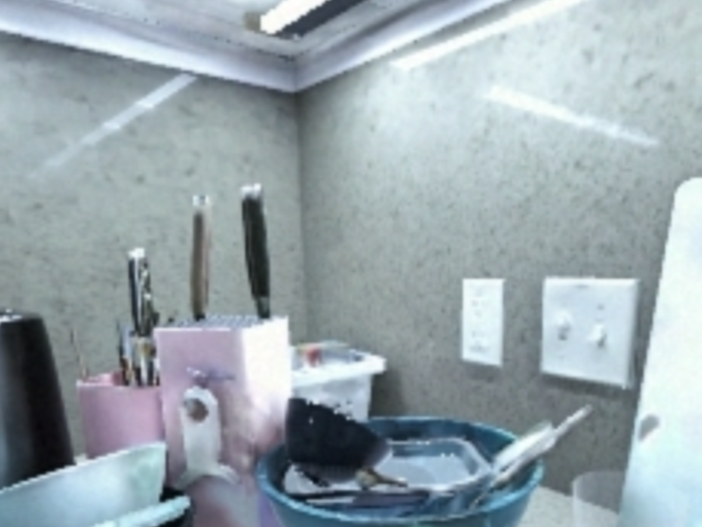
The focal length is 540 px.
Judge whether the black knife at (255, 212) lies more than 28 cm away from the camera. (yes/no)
Yes
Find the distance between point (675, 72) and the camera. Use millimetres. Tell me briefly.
Measured from the camera, point (675, 72) is 525 mm away.
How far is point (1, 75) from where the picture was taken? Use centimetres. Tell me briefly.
The camera is separated from point (1, 75) by 83.0 cm.
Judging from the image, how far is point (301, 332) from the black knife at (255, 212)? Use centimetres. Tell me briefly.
A string stretched from point (301, 332) to the black knife at (255, 212) would measure 55.3 cm.
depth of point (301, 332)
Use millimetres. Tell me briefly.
Along the camera's viewing axis, point (301, 332) is 1074 mm out.
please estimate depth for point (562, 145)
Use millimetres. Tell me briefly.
The distance from the camera to point (562, 145) is 623 mm.
